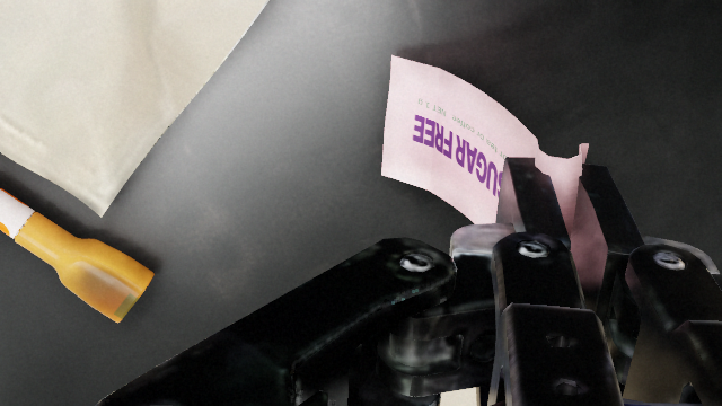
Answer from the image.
Question: Tell me how much more distant the pink packet near (457, 121) is than the point at (583, 268). Answer in cm. No need to be exact.
Answer: 5 cm

Question: What is the Euclidean distance between the point at (232, 56) and the pink packet near (457, 121), in cm? No need to be exact.
Answer: 6 cm

Question: The point at (164, 320): more than 20 cm from the lens or not?
Answer: yes

Question: Range to the point at (99, 65), in cm? No need to be exact.
Answer: 22 cm

Question: Give me the depth of the point at (40, 183). Answer in cm. No need to be exact.
Answer: 24 cm

